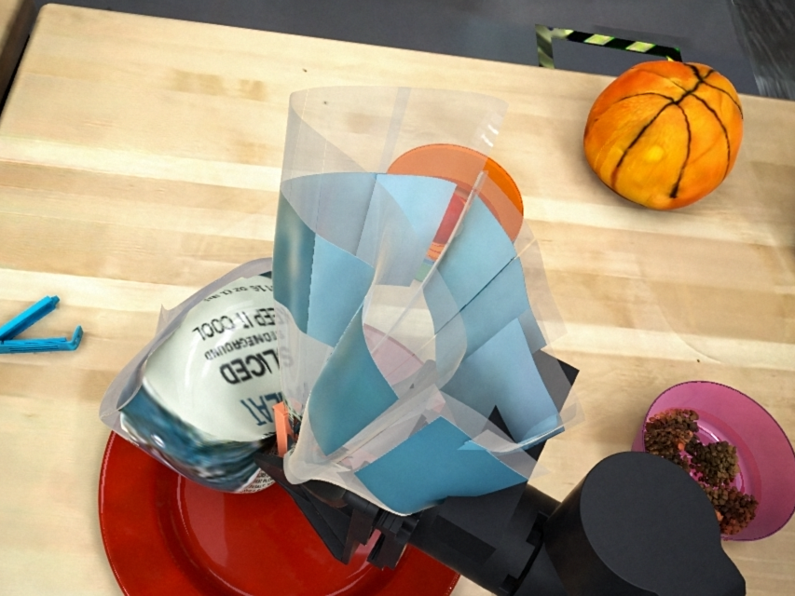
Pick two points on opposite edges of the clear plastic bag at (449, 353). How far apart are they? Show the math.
Real size ≈ 15.1 cm
Endpoints: (273, 244), (569, 428)
Apparent size = √((569 - 273)² + (428 - 244)²) = 349 px
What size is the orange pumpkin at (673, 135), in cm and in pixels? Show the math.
Real size ≈ 13.3 cm
Endpoints: (585, 128), (741, 142)
Apparent size = √((741 - 585)² + (142 - 128)²) = 157 px
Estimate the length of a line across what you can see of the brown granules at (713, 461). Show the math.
Real size ≈ 3.2 cm
Endpoints: (713, 443), (715, 486)
Apparent size = √((715 - 713)² + (486 - 443)²) = 43 px
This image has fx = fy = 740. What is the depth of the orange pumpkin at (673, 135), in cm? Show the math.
Distance from the camera = focal length · real size / apparent size = 740 · 13.3 / 157 = 62.7 cm
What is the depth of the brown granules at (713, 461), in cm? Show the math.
Distance from the camera = focal length · real size / apparent size = 740 · 3.2 / 43 = 55.1 cm
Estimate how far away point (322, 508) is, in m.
0.40
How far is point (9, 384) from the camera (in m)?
0.54
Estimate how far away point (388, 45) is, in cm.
218.2
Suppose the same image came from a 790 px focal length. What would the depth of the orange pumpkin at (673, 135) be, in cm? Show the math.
Distance from the camera = focal length · real size / apparent size = 790 · 13.3 / 157 = 66.9 cm
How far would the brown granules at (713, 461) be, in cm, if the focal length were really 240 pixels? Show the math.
Distance from the camera = focal length · real size / apparent size = 240 · 3.2 / 43 = 17.9 cm
